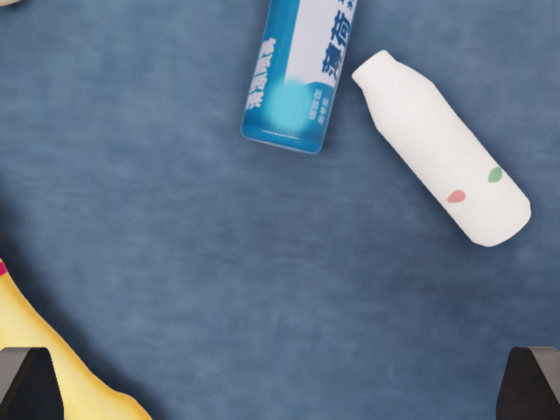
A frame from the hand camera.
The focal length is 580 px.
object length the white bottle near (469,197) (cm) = 11.7
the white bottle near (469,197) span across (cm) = 3.5
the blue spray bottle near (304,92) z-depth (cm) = 28.8
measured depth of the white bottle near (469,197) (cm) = 30.0
